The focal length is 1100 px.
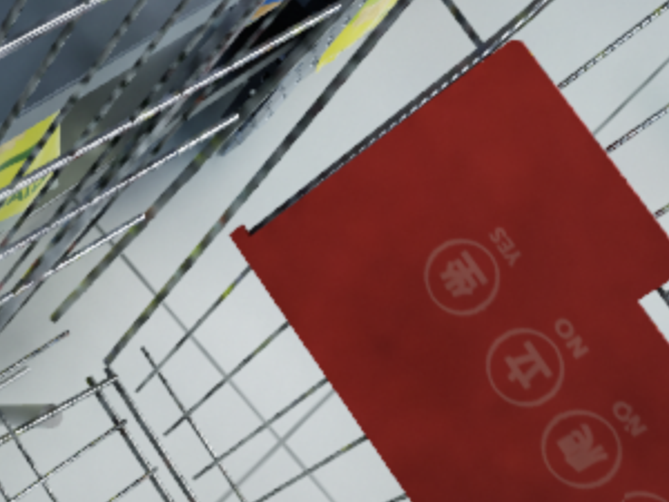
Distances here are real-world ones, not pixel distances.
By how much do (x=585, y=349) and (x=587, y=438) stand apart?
0.121ft

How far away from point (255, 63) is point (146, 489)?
433 millimetres

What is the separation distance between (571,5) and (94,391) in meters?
1.341

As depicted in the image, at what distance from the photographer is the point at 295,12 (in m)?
1.135

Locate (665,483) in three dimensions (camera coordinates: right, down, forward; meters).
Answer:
(0.130, 0.091, 0.439)

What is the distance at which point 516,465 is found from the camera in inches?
18.17

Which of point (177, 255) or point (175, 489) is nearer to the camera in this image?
point (175, 489)

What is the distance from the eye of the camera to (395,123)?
18.15 inches

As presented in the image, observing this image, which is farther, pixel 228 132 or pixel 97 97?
pixel 97 97

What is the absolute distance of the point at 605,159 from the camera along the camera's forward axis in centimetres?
42.7

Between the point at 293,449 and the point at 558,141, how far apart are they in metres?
0.795

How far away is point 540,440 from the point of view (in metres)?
0.456

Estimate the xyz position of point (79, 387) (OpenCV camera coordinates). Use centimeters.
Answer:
(-25.5, 13.6, 108.6)

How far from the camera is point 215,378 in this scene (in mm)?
1165

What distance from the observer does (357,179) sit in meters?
0.468

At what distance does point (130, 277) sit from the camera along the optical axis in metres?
1.167

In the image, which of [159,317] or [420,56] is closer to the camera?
[159,317]
